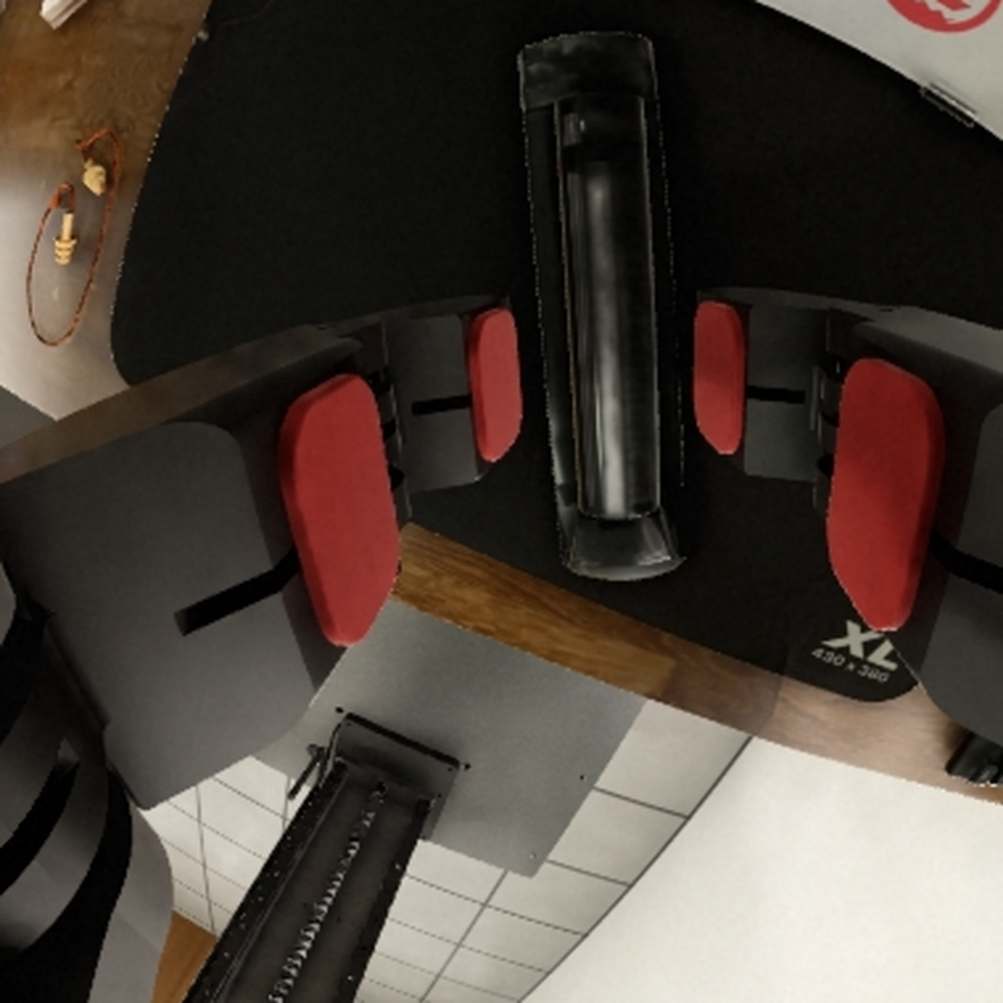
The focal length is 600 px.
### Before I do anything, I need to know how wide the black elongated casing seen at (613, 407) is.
2.8 cm.

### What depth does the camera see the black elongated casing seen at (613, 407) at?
19.1 cm.

